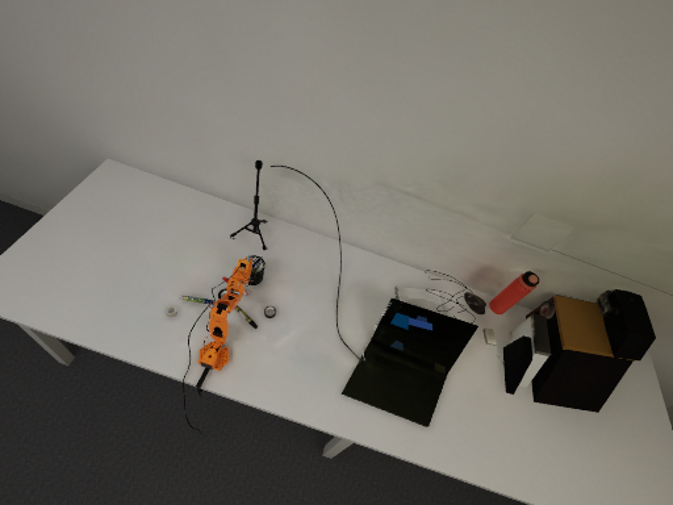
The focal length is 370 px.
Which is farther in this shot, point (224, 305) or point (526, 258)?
point (526, 258)

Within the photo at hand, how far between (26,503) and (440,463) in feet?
5.620

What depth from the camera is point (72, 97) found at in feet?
5.085

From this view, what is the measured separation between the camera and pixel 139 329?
134.5 centimetres

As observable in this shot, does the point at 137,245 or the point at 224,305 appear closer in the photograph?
the point at 224,305

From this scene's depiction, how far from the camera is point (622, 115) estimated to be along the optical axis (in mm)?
1051

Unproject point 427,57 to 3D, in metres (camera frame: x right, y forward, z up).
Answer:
(0.265, 1.071, 0.567)

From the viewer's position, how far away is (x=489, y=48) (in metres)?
1.013

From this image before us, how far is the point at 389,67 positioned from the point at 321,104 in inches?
10.52

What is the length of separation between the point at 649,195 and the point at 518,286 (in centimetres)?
55.1

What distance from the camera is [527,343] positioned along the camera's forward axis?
148.3cm

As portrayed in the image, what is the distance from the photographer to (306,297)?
1.570 m

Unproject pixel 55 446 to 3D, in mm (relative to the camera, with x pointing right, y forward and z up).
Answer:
(-1277, 1677, -882)

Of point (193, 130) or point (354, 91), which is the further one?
point (193, 130)

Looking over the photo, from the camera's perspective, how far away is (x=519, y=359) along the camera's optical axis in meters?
1.470

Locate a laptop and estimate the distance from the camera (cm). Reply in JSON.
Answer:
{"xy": [406, 330], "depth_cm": 143.8}

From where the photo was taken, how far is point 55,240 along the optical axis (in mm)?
1478

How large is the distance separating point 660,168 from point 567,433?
103.2 centimetres
